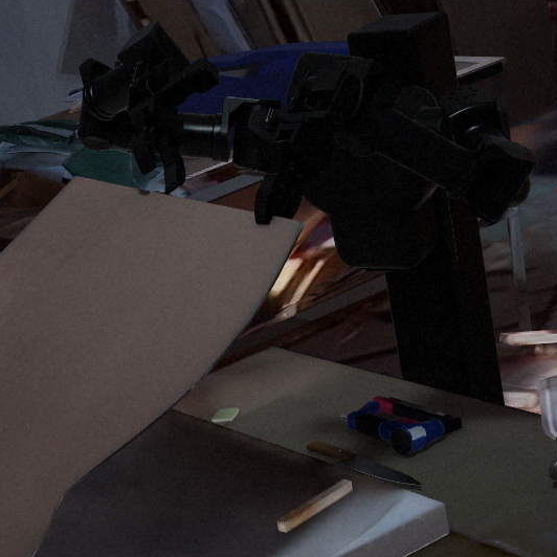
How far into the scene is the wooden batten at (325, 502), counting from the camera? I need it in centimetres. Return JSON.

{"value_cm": 283}

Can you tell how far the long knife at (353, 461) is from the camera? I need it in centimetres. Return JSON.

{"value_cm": 310}

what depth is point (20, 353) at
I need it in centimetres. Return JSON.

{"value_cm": 284}

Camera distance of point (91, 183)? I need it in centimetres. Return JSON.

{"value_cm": 314}

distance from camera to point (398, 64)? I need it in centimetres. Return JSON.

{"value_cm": 339}

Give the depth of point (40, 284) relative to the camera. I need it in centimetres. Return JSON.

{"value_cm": 297}

